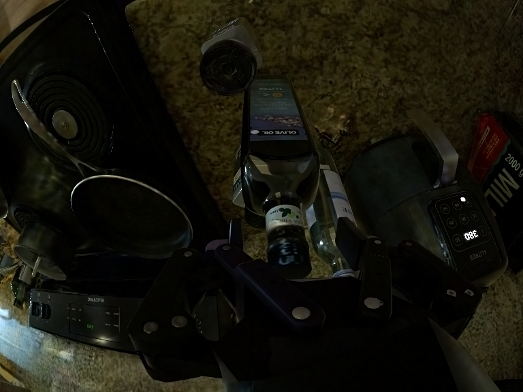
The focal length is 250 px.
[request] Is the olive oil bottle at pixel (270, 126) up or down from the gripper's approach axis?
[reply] You'd move up.
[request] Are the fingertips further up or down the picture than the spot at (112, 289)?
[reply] The fingertips are further up in the picture.
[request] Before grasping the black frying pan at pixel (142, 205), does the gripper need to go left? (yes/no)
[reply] yes
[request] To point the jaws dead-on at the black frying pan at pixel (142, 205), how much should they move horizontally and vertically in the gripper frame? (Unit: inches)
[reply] The gripper should go 9.7 in left and 3.6 in down.
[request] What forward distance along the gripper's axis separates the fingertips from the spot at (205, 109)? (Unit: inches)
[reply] The spot at (205, 109) is 10.8 in ahead.
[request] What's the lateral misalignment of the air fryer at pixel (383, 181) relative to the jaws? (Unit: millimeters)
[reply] From here, 193 mm right.
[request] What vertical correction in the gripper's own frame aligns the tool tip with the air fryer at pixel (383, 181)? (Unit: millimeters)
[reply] The up/down offset of the air fryer at pixel (383, 181) from the tool axis, in the gripper frame, is 20 mm down.
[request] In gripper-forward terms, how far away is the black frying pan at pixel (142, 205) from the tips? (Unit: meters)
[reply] 0.301 m more.
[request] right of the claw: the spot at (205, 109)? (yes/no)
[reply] no
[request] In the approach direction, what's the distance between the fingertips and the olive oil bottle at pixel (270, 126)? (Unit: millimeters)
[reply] Close to 97 mm.
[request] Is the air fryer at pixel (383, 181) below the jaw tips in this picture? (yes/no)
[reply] No.
